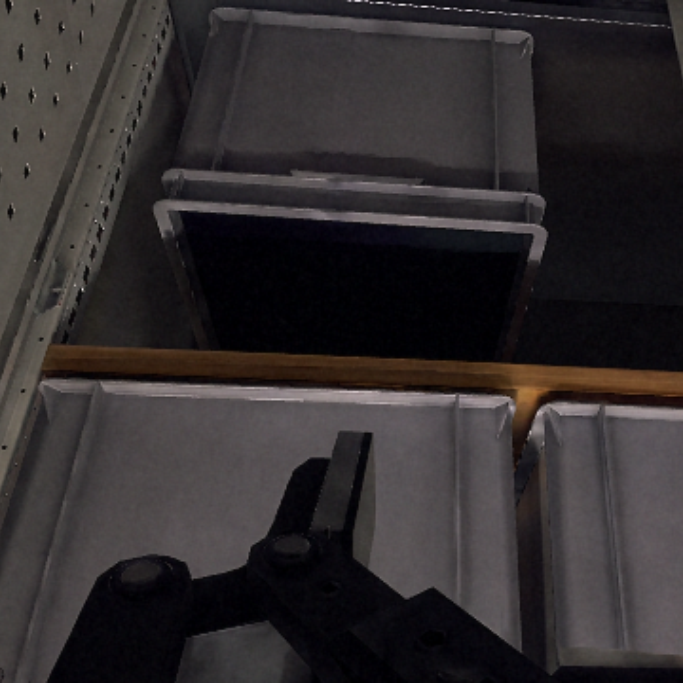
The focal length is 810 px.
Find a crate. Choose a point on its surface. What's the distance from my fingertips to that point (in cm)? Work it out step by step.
Where the fingertips would meet: at (584, 448), depth ≈ 16.8 cm
Crate: at (429, 158), depth ≈ 87.6 cm
Forward = object depth - fingertip depth = 87.6 - 16.8 = 70.8 cm
Right of the fingertips ≈ -5.5 cm
Down from the fingertips ≈ -22.1 cm
Distance = sqrt(forward^2 + right^2 + down^2) = sqrt(70.8^2 + (-5.5)^2 + (-22.1)^2) = 74.4 cm
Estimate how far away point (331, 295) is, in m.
0.944
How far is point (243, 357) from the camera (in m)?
0.686
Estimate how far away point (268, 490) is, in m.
0.628
